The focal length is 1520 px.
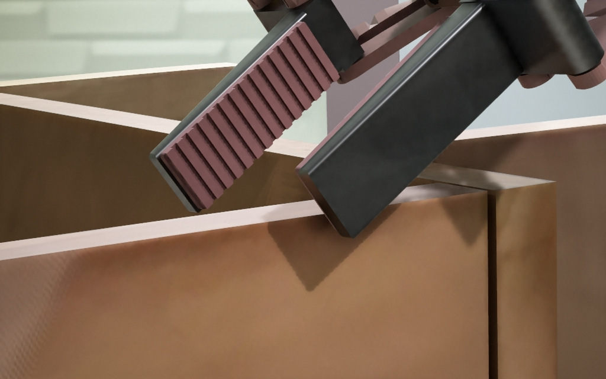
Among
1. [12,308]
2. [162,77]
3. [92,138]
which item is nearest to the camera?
[12,308]

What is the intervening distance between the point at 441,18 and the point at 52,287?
15.9 centimetres

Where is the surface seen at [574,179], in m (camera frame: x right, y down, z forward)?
(0.090, -0.003, 0.503)

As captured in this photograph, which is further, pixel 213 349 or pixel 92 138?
pixel 92 138

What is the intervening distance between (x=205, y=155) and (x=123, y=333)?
3.29 inches

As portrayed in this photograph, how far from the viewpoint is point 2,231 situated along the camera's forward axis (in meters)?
0.64

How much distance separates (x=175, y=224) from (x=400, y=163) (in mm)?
53

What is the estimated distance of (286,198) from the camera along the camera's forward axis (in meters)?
0.46

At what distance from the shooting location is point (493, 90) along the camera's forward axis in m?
0.36

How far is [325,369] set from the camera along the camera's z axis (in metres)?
0.36

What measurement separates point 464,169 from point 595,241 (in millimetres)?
108

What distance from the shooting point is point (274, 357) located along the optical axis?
351 mm

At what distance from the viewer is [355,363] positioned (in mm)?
364

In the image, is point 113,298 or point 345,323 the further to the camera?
point 345,323

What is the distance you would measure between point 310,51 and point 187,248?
101 millimetres

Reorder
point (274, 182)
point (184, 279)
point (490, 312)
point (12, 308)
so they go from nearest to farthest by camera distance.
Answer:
1. point (12, 308)
2. point (184, 279)
3. point (490, 312)
4. point (274, 182)

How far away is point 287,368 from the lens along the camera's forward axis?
0.35 metres

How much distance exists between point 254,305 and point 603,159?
0.659 feet

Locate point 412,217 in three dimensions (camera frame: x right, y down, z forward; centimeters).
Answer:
(2.7, 0.7, 36.9)

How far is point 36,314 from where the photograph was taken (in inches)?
12.47

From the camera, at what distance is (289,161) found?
0.46m

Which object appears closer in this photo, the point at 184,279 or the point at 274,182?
the point at 184,279

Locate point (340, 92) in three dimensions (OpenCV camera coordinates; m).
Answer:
(0.045, -0.117, 1.830)
